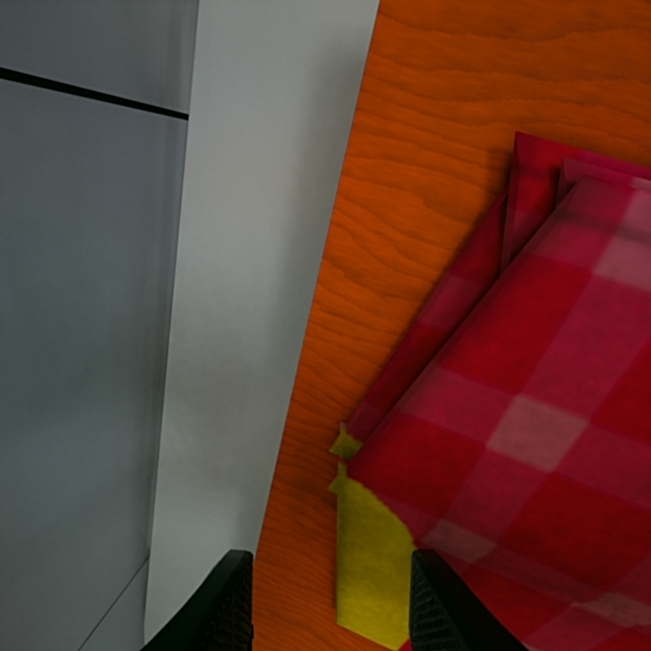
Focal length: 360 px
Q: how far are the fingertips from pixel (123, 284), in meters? Roughly 0.175 meters.
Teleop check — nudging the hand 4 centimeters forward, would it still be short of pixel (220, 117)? Yes.
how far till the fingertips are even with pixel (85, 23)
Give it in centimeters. Roughly 4.4 centimeters.
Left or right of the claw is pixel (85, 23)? Left.
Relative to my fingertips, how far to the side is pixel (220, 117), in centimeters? Left by 5.2 centimeters.
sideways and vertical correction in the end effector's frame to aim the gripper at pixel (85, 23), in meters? Left by 0.089 meters, up by 0.177 meters.
